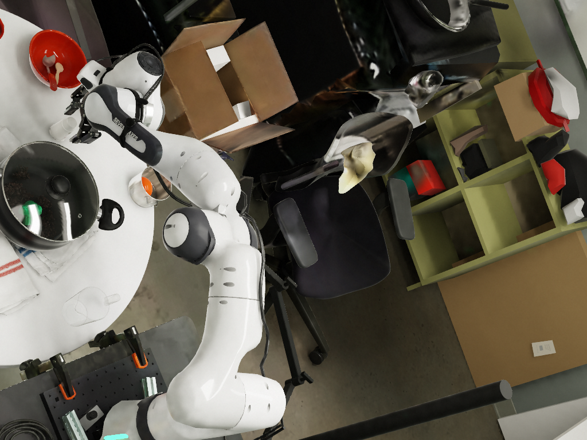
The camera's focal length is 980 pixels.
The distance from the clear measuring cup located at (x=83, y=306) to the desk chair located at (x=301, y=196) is 4.0 feet.
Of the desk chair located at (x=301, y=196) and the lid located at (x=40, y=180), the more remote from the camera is the desk chair.
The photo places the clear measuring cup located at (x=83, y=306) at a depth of 7.6 feet.
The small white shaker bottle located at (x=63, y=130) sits 7.8 feet from the camera.
